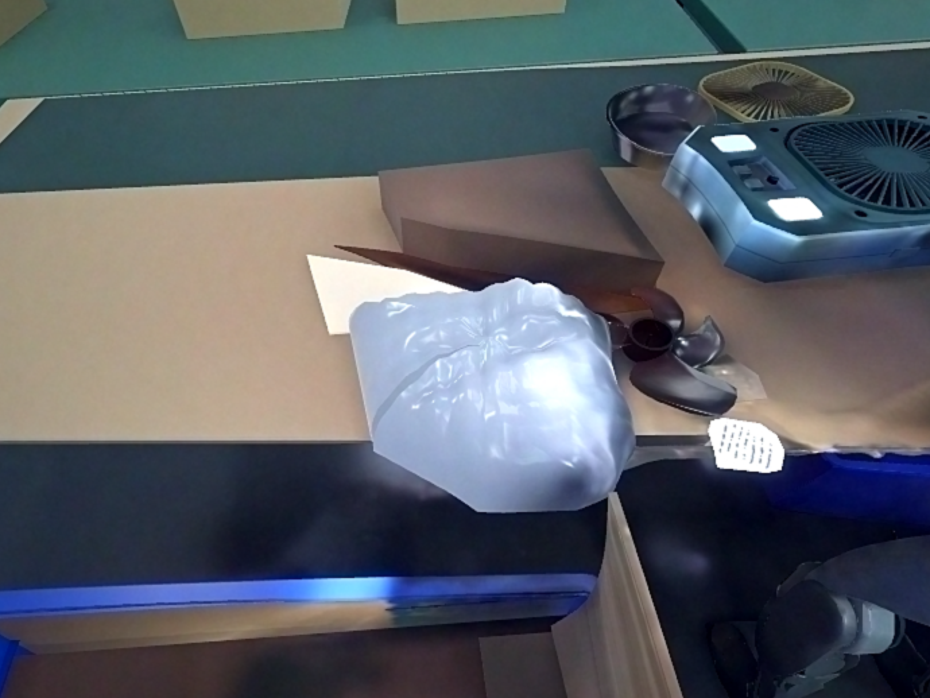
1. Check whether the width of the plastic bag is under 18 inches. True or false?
true
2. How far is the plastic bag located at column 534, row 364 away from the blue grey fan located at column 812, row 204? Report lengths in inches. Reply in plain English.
The distance of the plastic bag located at column 534, row 364 from the blue grey fan located at column 812, row 204 is about 13.0 inches.
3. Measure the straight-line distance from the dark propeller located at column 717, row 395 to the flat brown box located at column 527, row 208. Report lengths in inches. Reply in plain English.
The straight-line distance between the dark propeller located at column 717, row 395 and the flat brown box located at column 527, row 208 is 9.3 inches.
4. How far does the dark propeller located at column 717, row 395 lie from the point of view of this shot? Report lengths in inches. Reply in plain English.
The photo places the dark propeller located at column 717, row 395 at a depth of 14.5 inches.
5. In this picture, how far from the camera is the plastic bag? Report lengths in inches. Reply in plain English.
The plastic bag is at a depth of 12.6 inches.
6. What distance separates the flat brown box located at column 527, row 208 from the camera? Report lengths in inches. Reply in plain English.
The flat brown box located at column 527, row 208 appears at a camera distance of 18.3 inches.
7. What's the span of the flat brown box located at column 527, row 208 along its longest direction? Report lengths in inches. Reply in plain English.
Judging from the image, the flat brown box located at column 527, row 208 is about 10.2 inches long.
